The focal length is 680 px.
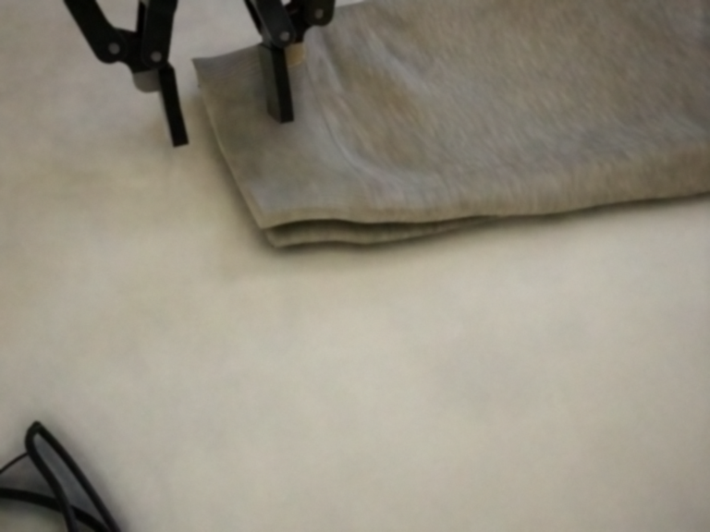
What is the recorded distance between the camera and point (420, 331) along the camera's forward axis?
1.191ft

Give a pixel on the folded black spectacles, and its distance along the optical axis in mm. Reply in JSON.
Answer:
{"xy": [30, 478], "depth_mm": 265}

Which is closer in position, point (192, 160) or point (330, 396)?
point (330, 396)

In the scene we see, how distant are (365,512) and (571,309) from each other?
16.9 cm

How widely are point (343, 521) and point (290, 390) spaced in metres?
0.065

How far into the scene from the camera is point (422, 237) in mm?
393

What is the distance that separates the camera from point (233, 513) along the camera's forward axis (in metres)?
0.298

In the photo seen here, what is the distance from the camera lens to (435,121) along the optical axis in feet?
1.336

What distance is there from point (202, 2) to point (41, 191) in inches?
6.88

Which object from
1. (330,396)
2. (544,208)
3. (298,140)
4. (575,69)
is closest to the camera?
(330,396)

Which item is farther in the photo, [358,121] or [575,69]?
[575,69]

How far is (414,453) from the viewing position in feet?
1.081

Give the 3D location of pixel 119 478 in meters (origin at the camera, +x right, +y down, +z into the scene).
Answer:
(-0.102, 0.092, 0.294)

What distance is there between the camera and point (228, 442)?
0.312m

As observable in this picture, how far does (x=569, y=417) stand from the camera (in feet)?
1.175

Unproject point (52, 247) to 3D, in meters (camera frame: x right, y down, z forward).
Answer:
(-0.151, -0.009, 0.339)

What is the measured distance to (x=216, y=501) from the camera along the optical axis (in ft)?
0.980

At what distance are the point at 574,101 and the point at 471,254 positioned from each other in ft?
0.482
